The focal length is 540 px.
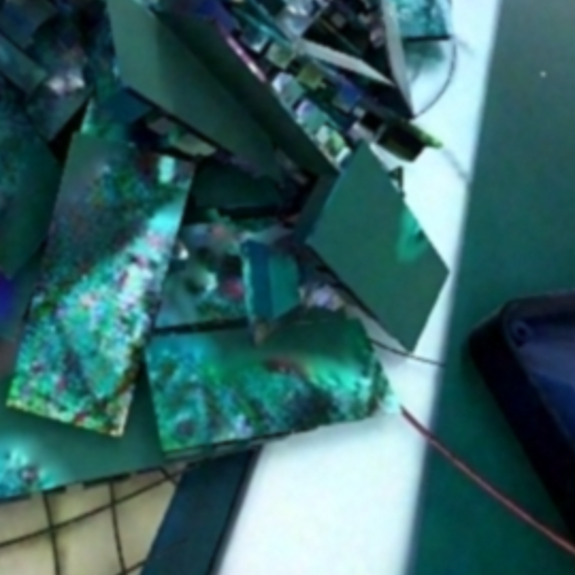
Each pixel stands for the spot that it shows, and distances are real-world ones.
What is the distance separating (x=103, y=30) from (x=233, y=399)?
107 mm

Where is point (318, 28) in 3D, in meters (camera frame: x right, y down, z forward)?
(0.011, -0.128, 0.263)

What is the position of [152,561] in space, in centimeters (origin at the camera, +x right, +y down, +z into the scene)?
(-3.9, 7.3, 14.7)

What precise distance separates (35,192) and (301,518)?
4.66 inches

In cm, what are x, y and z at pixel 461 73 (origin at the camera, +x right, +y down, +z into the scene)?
(9.0, -12.1, 31.9)

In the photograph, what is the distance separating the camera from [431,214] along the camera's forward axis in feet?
0.818

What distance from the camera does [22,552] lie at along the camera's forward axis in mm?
135

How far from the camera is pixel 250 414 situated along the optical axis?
0.162 metres

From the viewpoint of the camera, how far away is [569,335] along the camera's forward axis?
0.229 m

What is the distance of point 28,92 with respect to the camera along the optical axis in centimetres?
12.3

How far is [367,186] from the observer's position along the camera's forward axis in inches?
6.12

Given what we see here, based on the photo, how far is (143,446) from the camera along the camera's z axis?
15.3 centimetres

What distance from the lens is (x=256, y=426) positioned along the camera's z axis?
16.1 centimetres

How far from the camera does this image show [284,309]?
0.496 feet
